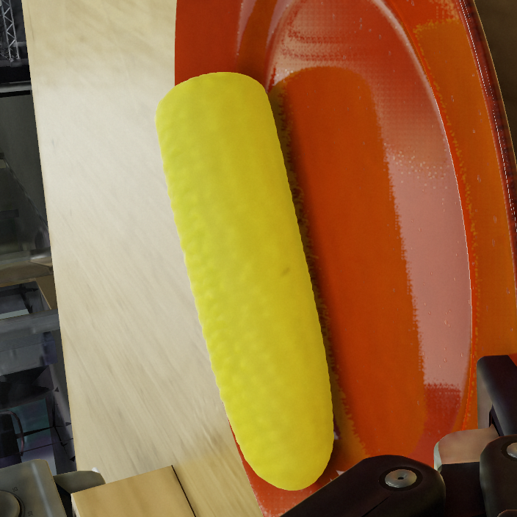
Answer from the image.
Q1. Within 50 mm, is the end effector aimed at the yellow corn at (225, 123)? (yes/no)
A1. no

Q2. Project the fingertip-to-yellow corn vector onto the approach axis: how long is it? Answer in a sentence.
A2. Moving straight along its axis, the tool tip reaches the level of the yellow corn after 144 mm.

